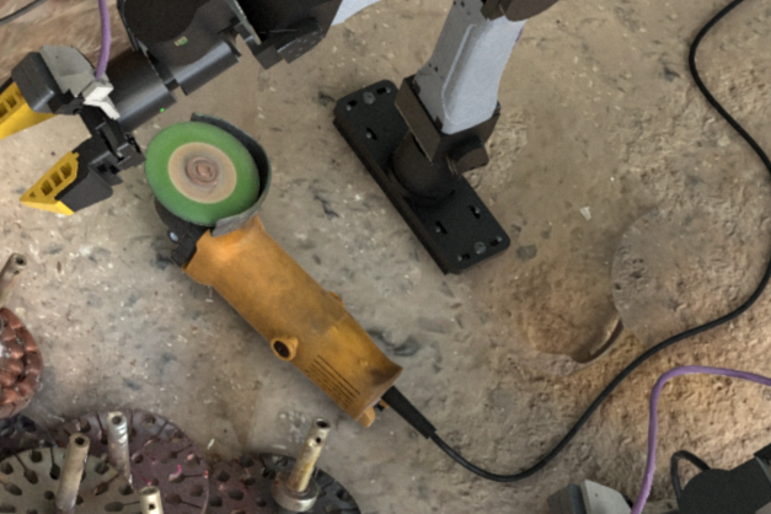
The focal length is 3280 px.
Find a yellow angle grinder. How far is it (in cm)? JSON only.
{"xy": [288, 305], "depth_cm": 281.3}
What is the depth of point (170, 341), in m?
2.830
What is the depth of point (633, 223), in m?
3.048
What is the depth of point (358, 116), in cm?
300.0
